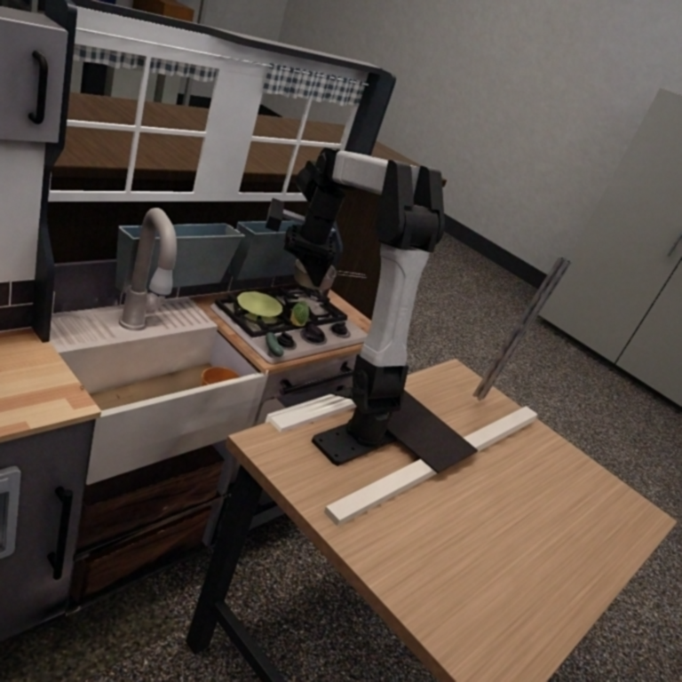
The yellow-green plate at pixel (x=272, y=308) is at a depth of 133.1 centimetres.
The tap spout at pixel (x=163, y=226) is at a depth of 101.3 centimetres.
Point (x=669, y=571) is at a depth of 191.6 centimetres.
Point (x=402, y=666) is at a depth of 136.7 centimetres.
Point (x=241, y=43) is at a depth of 106.0 centimetres.
